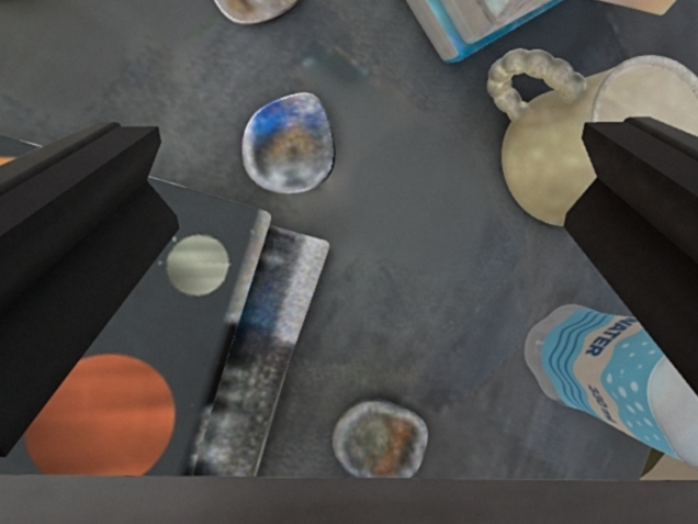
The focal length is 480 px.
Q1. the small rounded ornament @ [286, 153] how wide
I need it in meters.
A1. Approx. 0.055 m

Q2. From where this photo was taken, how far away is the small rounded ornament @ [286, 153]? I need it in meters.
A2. Approx. 0.285 m

